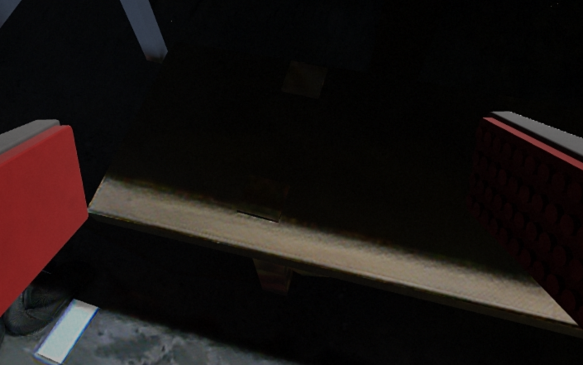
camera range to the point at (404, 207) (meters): 0.483
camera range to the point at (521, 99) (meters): 0.538
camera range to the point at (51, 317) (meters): 0.824
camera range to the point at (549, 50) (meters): 1.081
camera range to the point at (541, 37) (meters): 1.100
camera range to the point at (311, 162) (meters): 0.511
